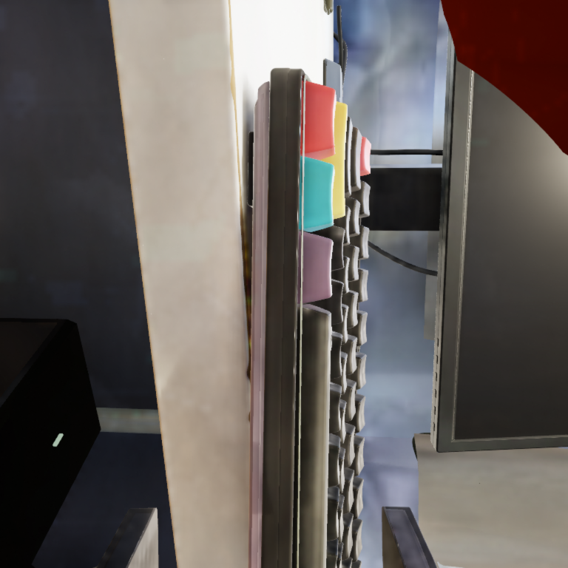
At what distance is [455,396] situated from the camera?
733 mm

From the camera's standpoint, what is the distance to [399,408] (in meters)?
1.12

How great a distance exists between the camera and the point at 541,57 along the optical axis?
0.02 metres

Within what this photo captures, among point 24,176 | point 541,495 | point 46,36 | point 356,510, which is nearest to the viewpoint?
point 356,510

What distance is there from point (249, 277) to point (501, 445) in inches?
24.65

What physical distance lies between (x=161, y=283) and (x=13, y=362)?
607mm

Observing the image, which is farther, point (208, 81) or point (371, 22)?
point (371, 22)

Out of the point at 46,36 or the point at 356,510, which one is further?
the point at 46,36

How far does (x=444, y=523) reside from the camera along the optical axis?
90.7cm

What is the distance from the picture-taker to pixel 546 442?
29.68 inches

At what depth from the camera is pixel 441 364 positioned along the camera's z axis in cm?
72.1

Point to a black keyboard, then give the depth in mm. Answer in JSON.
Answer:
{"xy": [288, 484], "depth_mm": 201}

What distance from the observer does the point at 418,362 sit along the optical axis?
1.08 m

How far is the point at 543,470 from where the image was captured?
0.89m

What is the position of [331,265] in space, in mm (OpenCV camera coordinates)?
(16, -7, 222)

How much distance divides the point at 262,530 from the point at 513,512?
791mm

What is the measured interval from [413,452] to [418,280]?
308 millimetres

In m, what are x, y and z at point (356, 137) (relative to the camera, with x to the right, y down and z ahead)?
(0.029, -0.059, 0.257)
